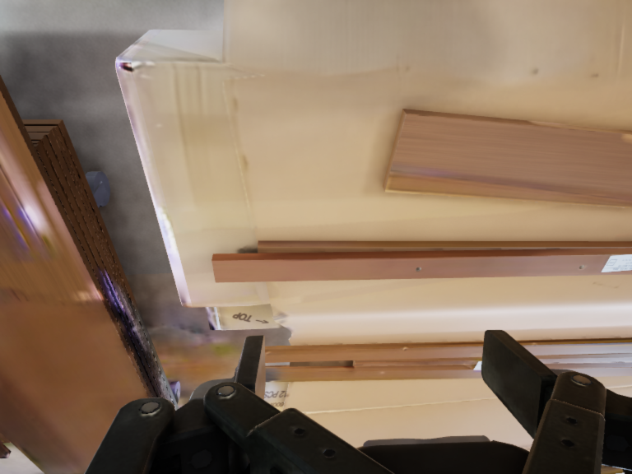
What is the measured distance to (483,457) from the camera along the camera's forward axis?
0.276ft

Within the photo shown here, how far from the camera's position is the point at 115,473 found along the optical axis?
0.077 metres

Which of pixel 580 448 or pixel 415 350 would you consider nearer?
pixel 580 448

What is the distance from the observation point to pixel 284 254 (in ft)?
2.033

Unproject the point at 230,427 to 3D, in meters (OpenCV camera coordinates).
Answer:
(-0.020, 0.046, 0.093)

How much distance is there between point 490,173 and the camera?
555 mm

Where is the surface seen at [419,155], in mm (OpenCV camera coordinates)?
(141, -111, 530)

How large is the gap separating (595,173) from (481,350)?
69.4 centimetres

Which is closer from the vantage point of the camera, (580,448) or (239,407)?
(580,448)

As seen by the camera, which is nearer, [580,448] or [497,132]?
[580,448]

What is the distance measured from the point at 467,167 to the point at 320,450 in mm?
534

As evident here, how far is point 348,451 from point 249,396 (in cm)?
3.5

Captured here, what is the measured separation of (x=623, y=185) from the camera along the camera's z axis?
58.5 centimetres

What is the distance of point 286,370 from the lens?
1.089 meters

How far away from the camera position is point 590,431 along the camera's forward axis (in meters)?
0.082

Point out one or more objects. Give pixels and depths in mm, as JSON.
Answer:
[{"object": "brown wooden plank", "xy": [392, 267], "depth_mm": 637}, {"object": "wide brown board", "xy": [532, 146], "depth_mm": 532}, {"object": "long brown plank", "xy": [283, 355], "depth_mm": 1065}]

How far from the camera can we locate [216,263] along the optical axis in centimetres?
60.5

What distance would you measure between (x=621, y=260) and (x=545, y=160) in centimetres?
27.3
